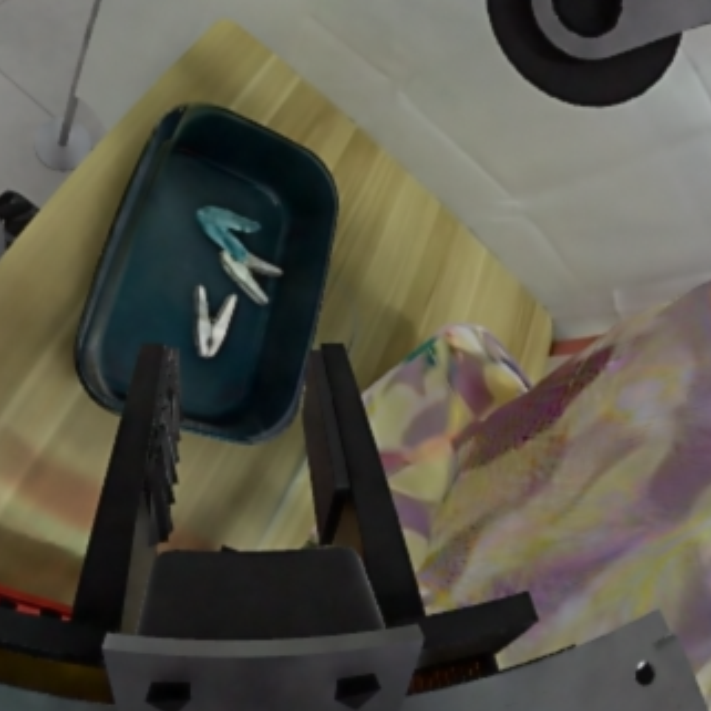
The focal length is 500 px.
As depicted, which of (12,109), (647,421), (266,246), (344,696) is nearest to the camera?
(344,696)

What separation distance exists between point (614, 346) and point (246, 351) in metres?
0.28

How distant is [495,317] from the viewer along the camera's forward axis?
2.050 feet

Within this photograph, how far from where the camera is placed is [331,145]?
48.9 cm

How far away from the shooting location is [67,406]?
12.82 inches

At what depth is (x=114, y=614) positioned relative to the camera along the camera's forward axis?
0.235 feet

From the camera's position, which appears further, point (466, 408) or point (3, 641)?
point (466, 408)

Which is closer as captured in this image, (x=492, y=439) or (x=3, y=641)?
(x=3, y=641)

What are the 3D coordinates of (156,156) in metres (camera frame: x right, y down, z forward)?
(-0.163, -0.162, 0.366)

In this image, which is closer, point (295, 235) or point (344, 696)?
point (344, 696)

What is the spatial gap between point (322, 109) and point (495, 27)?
16.33 inches

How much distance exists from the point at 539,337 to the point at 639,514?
512 mm

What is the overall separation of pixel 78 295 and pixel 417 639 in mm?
366

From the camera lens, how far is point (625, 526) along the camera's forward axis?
202 mm

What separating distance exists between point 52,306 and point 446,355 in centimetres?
30.4

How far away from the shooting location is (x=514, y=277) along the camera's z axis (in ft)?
2.17

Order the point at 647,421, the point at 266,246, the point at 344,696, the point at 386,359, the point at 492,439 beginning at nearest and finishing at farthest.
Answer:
the point at 344,696 < the point at 647,421 < the point at 492,439 < the point at 266,246 < the point at 386,359

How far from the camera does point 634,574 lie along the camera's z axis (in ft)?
0.61

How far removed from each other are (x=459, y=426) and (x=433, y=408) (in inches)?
0.96

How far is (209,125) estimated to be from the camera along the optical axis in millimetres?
364

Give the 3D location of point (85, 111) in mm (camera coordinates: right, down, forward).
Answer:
(-645, -573, 977)

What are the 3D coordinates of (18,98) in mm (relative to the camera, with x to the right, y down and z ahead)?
(-784, -579, 871)

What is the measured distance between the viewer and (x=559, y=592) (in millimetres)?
210
